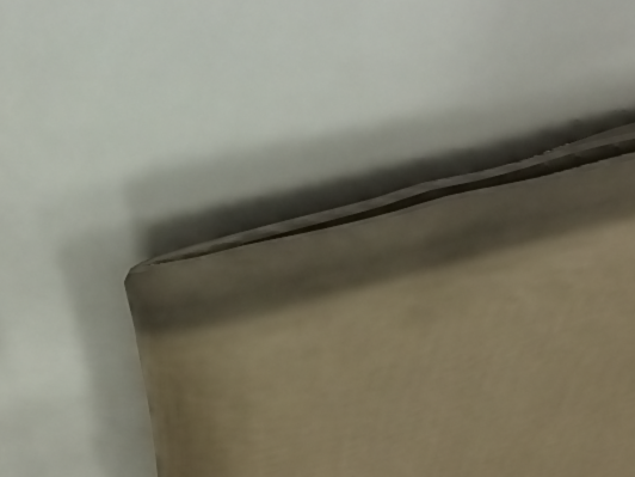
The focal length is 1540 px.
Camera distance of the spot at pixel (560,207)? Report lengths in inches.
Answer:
4.9 in
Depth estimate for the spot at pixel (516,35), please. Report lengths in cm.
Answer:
11.1 cm
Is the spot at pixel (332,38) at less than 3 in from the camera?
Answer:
no
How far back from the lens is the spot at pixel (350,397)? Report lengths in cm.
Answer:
14.2 cm
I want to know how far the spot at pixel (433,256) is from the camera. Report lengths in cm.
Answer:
12.4 cm
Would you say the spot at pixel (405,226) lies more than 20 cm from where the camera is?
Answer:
no
